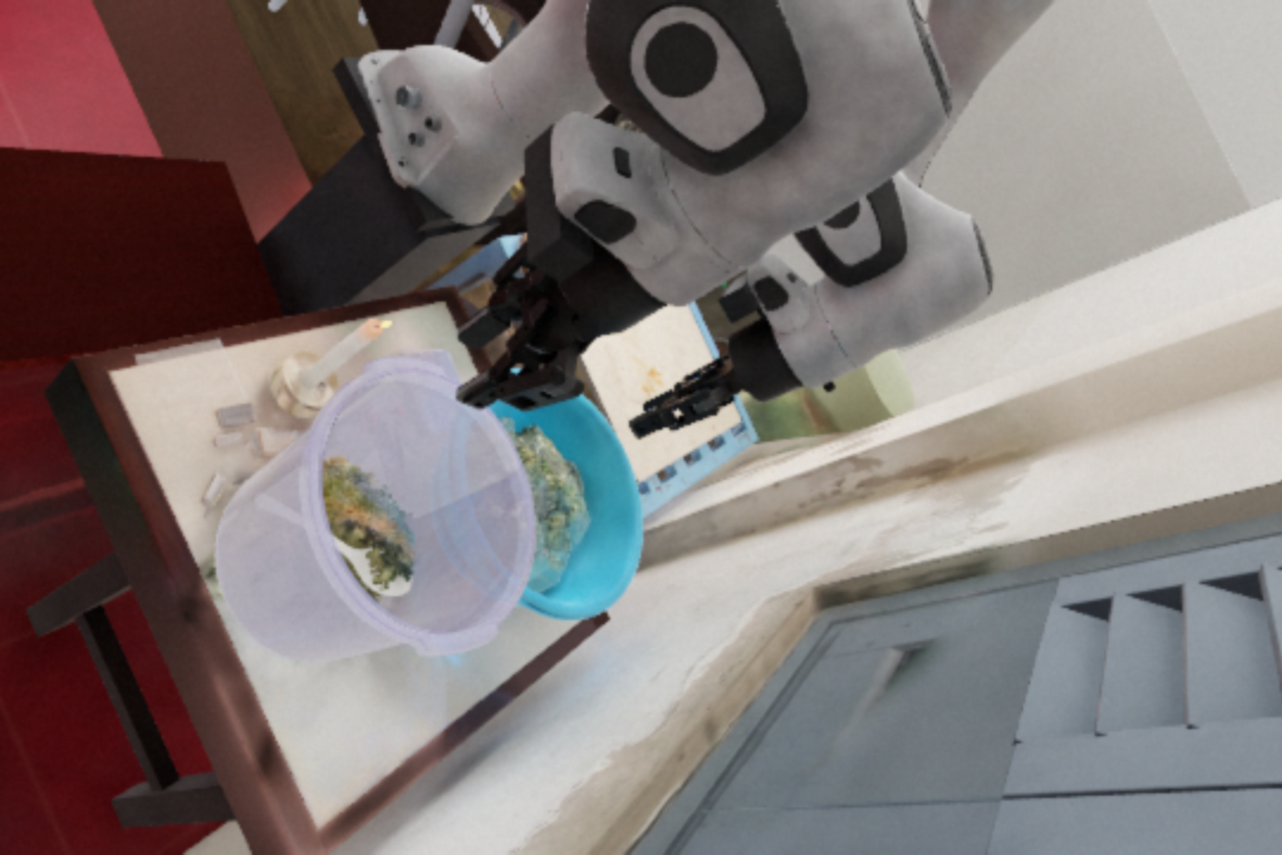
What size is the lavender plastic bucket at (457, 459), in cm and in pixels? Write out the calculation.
Real span ≈ 24.4 cm
Opposite edges: (275, 655), (503, 427)
Apparent span = sqrt((503 - 275)^2 + (655 - 427)^2) = 322 px
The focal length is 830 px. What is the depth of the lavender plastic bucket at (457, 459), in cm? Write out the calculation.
Depth = focal length * real span / apparent span = 830 * 24.4 / 322 = 62.9 cm
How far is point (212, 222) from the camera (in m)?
1.000
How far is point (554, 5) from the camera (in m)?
0.772
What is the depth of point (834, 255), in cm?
69.3
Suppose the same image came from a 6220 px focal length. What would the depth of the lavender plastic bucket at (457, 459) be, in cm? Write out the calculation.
Depth = focal length * real span / apparent span = 6220 * 24.4 / 322 = 471.3 cm
